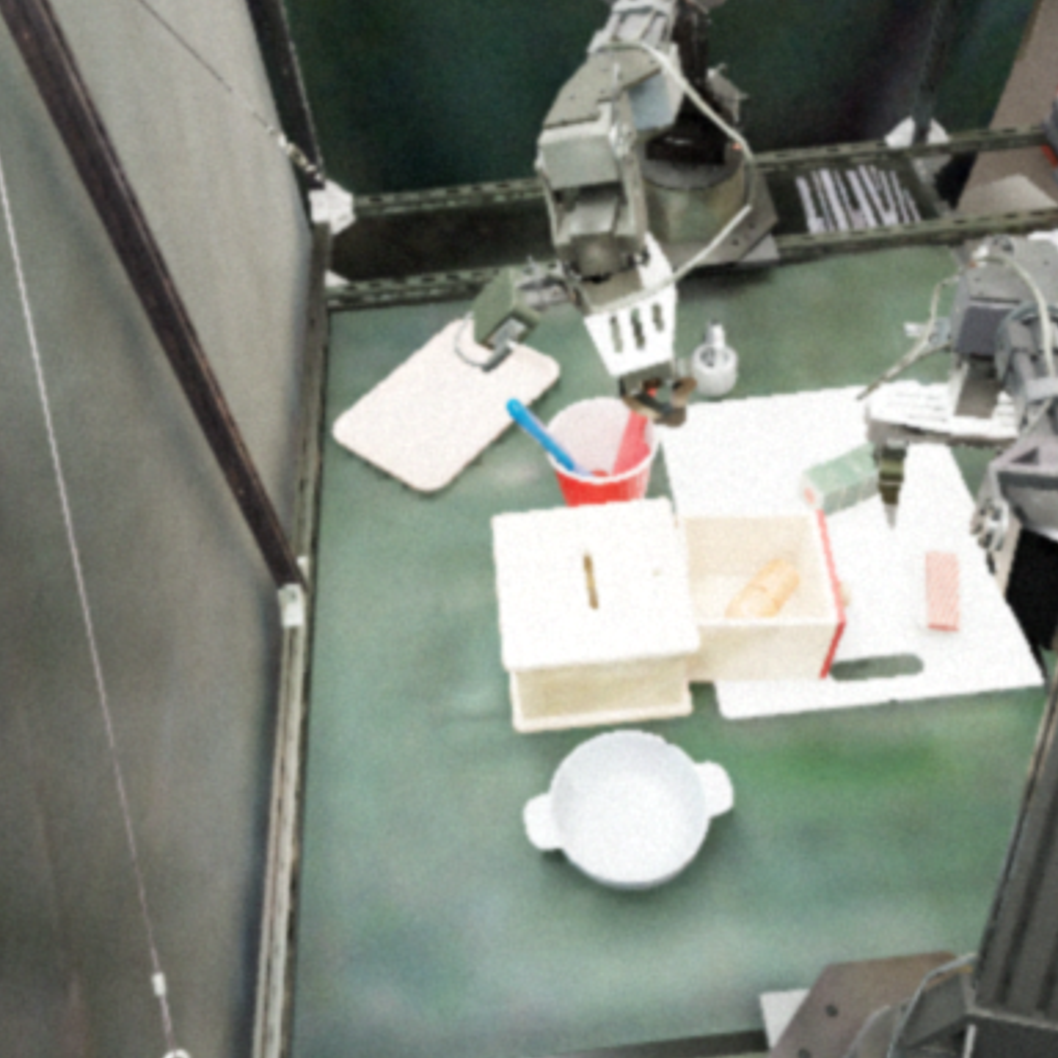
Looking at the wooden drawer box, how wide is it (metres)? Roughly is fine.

0.15 metres

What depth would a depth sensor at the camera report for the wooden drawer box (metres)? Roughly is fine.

0.81 metres

